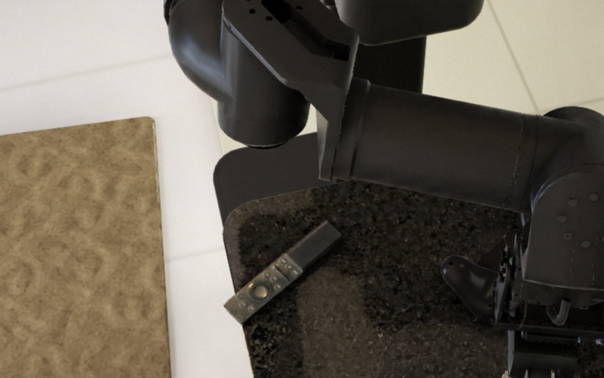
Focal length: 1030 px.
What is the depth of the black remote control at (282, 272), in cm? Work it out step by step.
True span ≈ 16.2 cm
Edge pixels: (232, 315), (335, 228)
Span in pixels = √((335 - 232)² + (315 - 228)²) = 135 px
Distance = focal length × true span / span in pixels = 1030 × 16.2 / 135 = 123.6 cm
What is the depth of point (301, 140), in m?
2.202
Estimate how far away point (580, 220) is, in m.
0.722
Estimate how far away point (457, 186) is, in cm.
76.6
